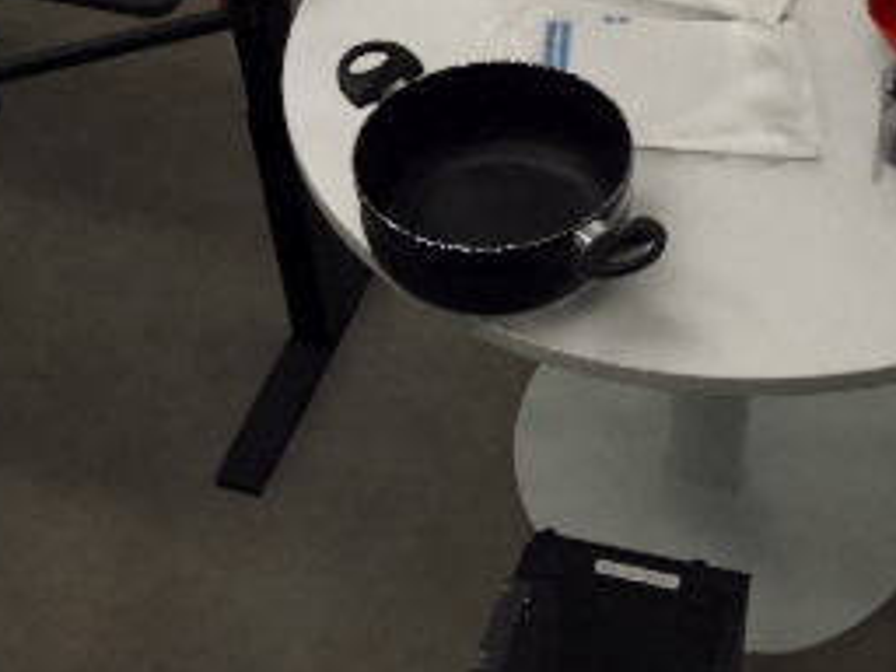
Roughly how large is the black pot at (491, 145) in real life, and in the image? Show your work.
Actual size ≈ 24.9 cm
Opposite edges: (357, 192), (633, 146)
Size in the image = sqrt((633 - 357)^2 + (192 - 146)^2) = 280 px
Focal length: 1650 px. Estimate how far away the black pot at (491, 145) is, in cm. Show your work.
Distance = focal length * actual size / size in the image = 1650 * 24.9 / 280 = 146.7 cm
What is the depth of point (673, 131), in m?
1.564
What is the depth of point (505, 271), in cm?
134.7
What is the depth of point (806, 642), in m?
1.956
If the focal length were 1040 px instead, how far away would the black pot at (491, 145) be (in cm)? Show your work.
Distance = focal length * actual size / size in the image = 1040 * 24.9 / 280 = 92.5 cm
